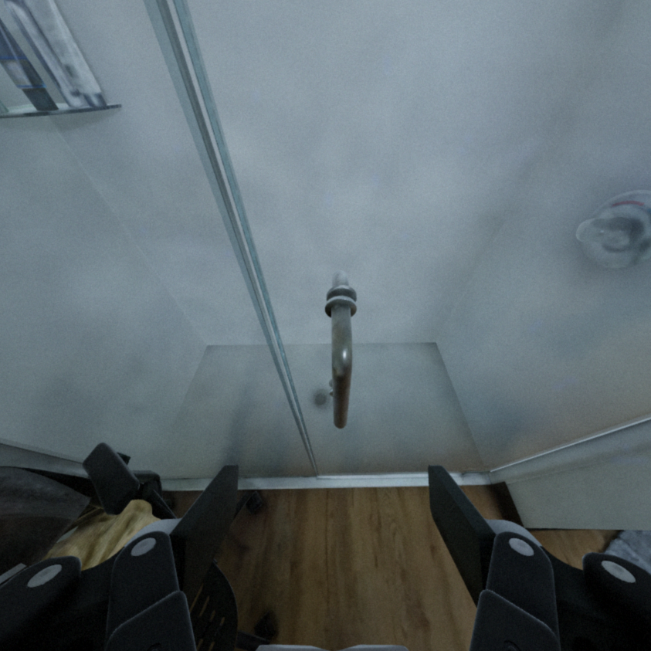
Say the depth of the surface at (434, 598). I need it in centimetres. 93.1 cm.
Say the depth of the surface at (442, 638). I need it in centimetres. 88.5 cm.
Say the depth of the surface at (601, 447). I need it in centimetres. 61.0 cm.
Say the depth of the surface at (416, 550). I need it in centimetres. 99.9 cm.
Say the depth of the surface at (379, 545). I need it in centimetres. 101.6 cm.
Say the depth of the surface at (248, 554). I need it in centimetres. 103.1 cm.
